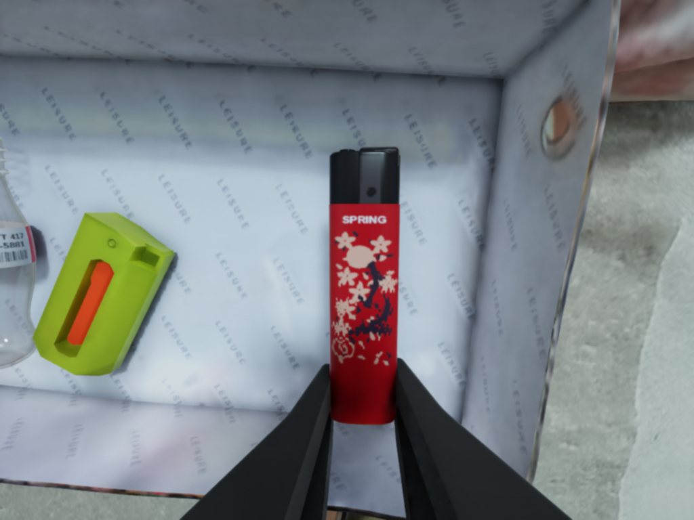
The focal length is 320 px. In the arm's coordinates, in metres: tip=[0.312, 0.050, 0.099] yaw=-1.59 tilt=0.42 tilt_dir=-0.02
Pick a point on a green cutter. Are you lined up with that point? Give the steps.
Green cutter: pixel (90, 318)
Spot straight below the gripper: (361, 340)
Offset right in the image ~ -0.120 m
Offset up in the image ~ 0.016 m
Image right, in the arm's axes = (cos(yaw), sin(yaw)) = (cos(-1.59), sin(-1.59)) = (-0.019, -1.000)
Image up, in the arm's axes = (-sin(yaw), cos(yaw)) = (1.000, -0.019)
Move = offset right * image right + offset up * image up = -0.120 * (-0.019, -1.000) + 0.016 * (1.000, -0.019) = (0.018, 0.120) m
Goal = tip + move = (0.312, 0.050) + (0.018, 0.120) = (0.330, 0.170) m
Length of the move = sqrt(0.018**2 + 0.120**2) = 0.121 m
Lined up (within 0.02 m)? 0.121 >= 0.02, so no
